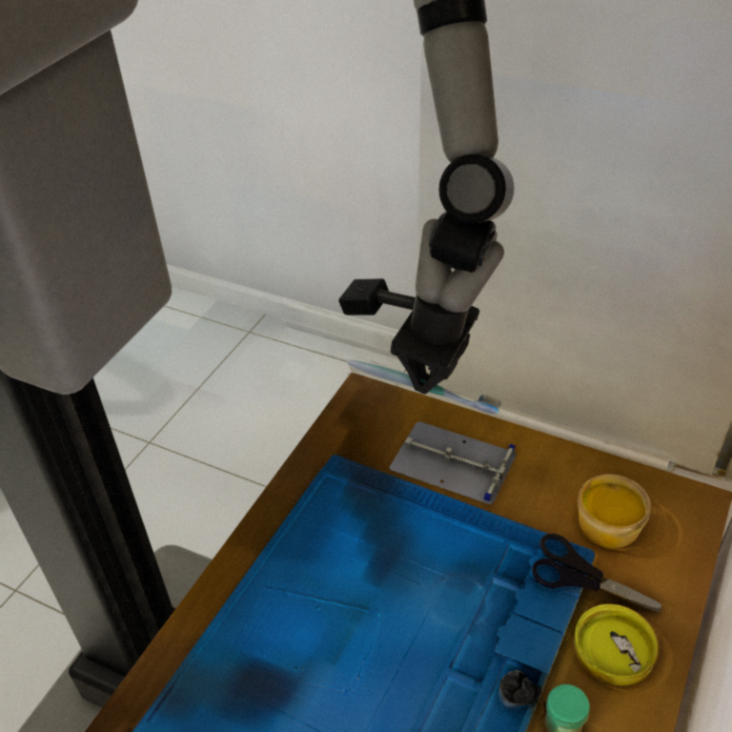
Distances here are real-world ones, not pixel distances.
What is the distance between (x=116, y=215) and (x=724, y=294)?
3.954 feet

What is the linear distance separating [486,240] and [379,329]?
1.33m

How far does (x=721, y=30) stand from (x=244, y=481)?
126.2 centimetres

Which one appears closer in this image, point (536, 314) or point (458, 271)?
point (458, 271)

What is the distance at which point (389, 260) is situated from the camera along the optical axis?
2.04 meters

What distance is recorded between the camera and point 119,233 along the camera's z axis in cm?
74.5

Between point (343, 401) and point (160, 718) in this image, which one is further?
point (343, 401)

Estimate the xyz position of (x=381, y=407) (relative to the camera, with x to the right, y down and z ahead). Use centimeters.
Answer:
(1.9, 5.0, 102.7)

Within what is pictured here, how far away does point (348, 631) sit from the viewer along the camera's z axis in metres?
0.81

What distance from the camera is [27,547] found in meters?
1.79

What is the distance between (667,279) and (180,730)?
121.9 centimetres

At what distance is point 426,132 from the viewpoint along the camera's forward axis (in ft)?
5.34

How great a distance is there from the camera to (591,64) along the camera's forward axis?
141.0cm

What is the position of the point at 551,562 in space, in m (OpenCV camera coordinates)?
(0.177, 0.188, 0.821)

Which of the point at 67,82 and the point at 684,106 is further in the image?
the point at 684,106

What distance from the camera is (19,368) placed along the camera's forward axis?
749 mm

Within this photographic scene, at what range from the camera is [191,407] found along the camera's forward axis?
207.9cm
